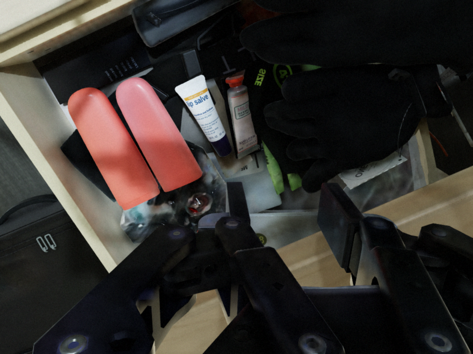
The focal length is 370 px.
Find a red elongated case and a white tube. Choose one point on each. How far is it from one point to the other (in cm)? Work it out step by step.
Red elongated case: pixel (97, 116), depth ≈ 33.0 cm
White tube: pixel (193, 97), depth ≈ 33.5 cm
Difference across the image ≈ 8.8 cm
Depth difference = 33.5 − 33.0 = 0.5 cm
Straight-line distance = √(difference across the image² + depth difference²) = √(8.8² + 0.5²) = 8.8 cm
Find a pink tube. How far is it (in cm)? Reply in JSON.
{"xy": [247, 131], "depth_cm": 37.0}
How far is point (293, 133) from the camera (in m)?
0.342
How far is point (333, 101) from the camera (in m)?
0.299
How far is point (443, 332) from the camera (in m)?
0.075
